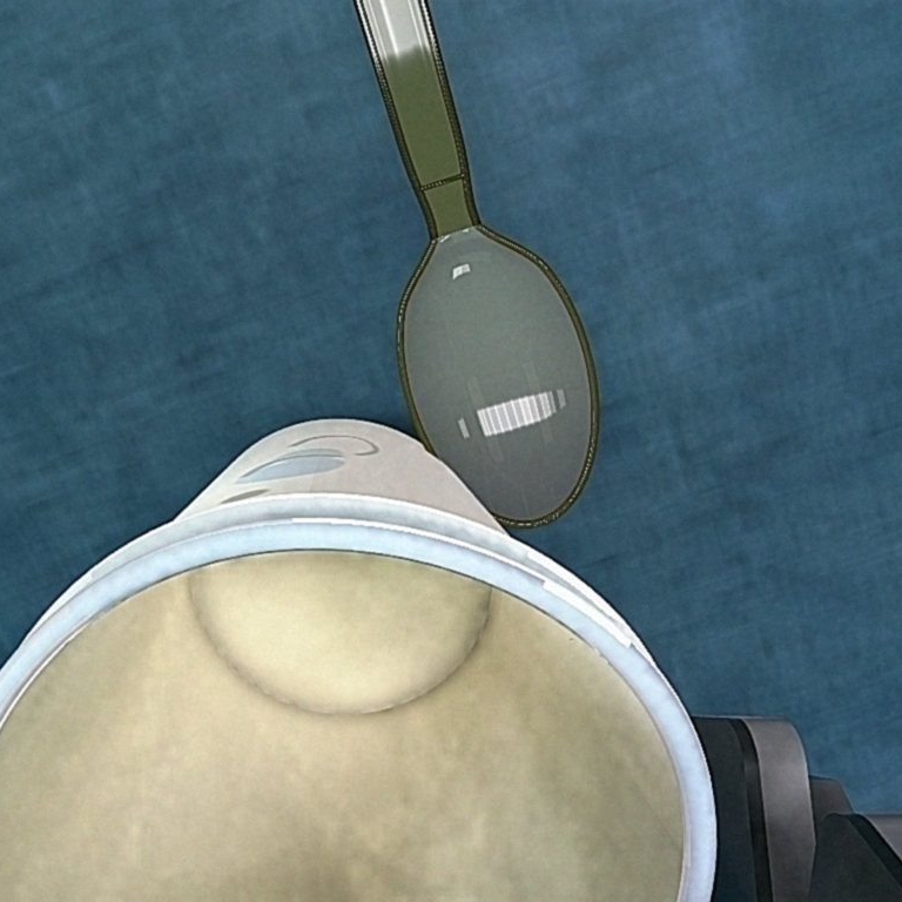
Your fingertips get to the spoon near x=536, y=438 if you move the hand 3.3 cm right, 2.0 cm up and 8.0 cm forward.
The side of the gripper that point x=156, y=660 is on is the left.
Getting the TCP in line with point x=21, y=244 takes 5.5 cm left and 5.2 cm up.
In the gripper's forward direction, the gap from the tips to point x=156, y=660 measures 5.2 cm.
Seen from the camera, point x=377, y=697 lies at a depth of 16.3 cm.
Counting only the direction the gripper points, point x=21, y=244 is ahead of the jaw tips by 8.5 cm.
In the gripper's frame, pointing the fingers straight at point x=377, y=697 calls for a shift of 0.5 cm right and 2.5 cm down.
